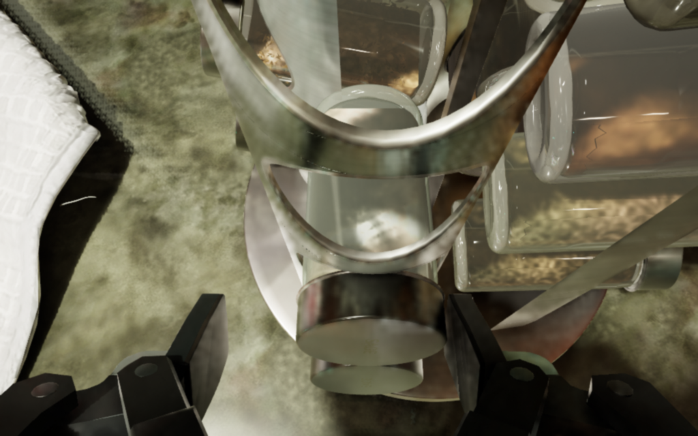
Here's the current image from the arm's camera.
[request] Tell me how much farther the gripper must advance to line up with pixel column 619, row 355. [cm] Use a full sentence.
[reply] The forward offset of pixel column 619, row 355 from the gripper's fingertips along the approach axis is 8.3 centimetres.
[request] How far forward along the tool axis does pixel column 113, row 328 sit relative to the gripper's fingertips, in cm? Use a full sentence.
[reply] Projected onto the approach axis, the distance from the fingertips to pixel column 113, row 328 comes to 10.1 centimetres.
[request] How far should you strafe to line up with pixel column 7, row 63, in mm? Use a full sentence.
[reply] The sideways correction needed to align the end effector with pixel column 7, row 63 is 197 millimetres to the left.
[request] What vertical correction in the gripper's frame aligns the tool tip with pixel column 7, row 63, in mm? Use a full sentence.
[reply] The gripper's vertical error to pixel column 7, row 63, expressed in its own frame, is 70 millimetres up.
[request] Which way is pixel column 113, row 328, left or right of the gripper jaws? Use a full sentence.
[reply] Relative to the end effector, pixel column 113, row 328 falls on the left.
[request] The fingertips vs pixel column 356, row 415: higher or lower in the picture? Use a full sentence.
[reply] In the picture, the fingertips appear higher than pixel column 356, row 415.
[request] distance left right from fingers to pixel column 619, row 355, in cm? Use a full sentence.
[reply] In the left-right direction, pixel column 619, row 355 is displaced from the claw by 14.2 centimetres to the right.
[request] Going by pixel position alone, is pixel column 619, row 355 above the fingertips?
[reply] No.
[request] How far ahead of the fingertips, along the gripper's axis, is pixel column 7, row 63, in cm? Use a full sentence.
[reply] Depth-wise, along the approach, pixel column 7, row 63 lies in front of the fingers by 16.9 centimetres.
